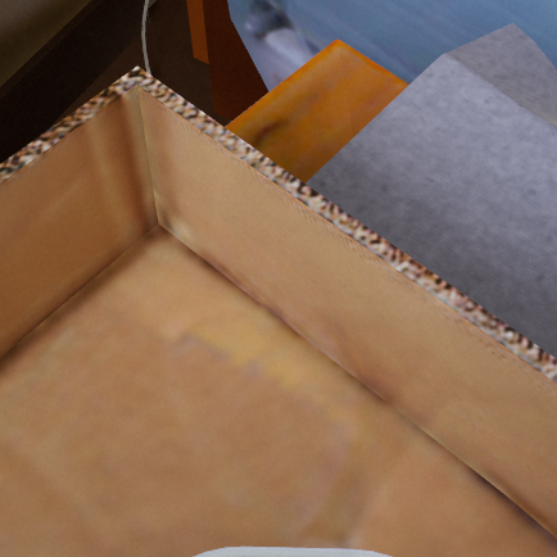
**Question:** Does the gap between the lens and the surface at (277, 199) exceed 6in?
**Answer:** yes

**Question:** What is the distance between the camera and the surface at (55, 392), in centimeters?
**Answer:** Depth: 22.7cm.

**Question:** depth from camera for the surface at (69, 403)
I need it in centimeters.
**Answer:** Maybe 22.5cm.

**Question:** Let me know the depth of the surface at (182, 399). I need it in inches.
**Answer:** That's 8.8in.

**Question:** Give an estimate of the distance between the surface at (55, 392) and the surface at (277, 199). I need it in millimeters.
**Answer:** I'd say 84mm.

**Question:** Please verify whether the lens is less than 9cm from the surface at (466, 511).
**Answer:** no

